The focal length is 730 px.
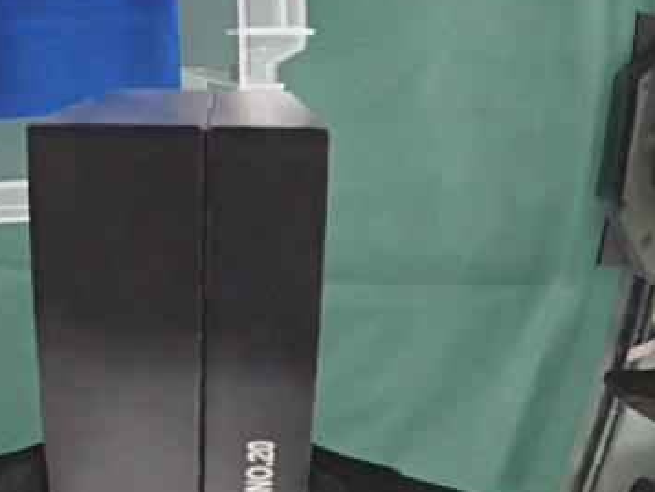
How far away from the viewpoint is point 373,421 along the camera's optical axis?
503 mm

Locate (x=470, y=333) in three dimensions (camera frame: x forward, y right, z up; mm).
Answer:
(505, 101, -61)

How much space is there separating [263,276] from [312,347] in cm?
1.6

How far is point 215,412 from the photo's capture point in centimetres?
13.2

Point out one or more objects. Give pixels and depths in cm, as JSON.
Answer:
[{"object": "blue slab", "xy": [59, 13], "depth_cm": 33.8}]

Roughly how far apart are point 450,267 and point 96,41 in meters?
0.268

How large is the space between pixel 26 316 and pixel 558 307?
14.49 inches

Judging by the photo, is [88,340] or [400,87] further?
[400,87]

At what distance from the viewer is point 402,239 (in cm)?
46.5

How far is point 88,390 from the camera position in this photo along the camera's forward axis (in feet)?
0.418

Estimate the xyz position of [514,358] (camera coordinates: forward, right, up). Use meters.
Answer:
(0.525, 0.139, -0.083)

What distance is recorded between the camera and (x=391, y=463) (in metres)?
0.520

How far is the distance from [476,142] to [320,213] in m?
0.357

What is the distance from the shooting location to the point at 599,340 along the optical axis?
0.548 metres

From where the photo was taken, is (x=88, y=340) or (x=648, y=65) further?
(x=648, y=65)

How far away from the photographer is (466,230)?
0.479 metres

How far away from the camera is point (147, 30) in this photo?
13.90 inches

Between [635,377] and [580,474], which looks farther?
[580,474]
